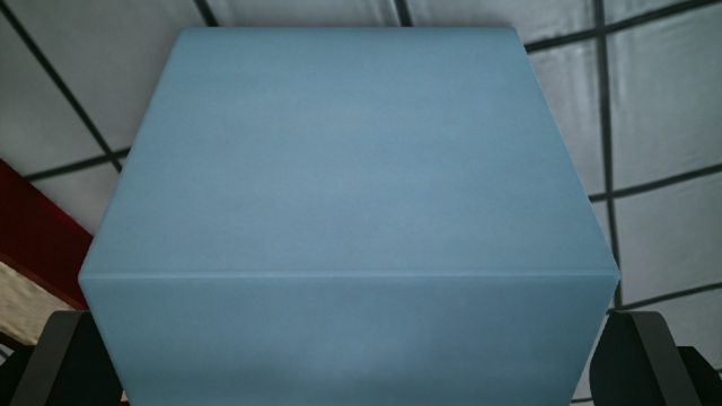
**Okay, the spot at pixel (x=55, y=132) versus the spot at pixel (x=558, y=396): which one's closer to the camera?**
The spot at pixel (x=558, y=396) is nearer the lens.

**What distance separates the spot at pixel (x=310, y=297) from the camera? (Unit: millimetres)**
The camera is 86 millimeters from the spot at pixel (x=310, y=297).

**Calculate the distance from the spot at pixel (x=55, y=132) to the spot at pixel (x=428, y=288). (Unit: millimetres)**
About 108 millimeters apart.

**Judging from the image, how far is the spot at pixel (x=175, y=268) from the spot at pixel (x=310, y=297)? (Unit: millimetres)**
Around 18 millimeters, point to point.

